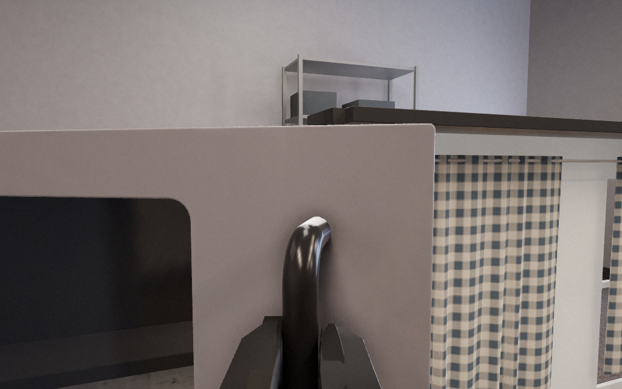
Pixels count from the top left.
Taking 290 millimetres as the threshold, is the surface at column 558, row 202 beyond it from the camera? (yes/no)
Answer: Yes.
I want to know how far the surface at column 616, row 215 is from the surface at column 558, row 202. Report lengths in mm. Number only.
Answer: 97
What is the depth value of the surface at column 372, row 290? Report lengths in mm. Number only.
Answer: 132
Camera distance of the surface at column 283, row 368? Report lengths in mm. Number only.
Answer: 109
